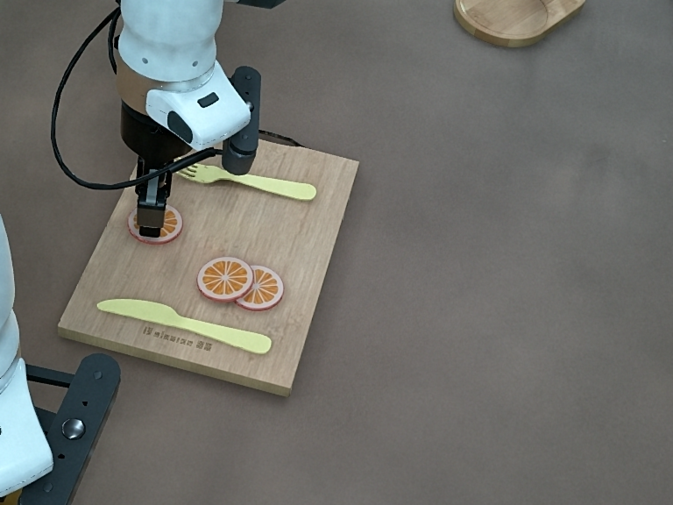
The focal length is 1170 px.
> farther from camera: pixel (333,41) than the yellow knife located at (250,341)?
Yep.
> Quick one: depth of the wooden cutting board located at (234,226)?
1.26 metres.
> How much distance separates the camera from the orange slice located at (267,287)?
1.20 metres.
> Please tell me the depth of pixel (591,24) as seen from the camera.
1.61 metres.
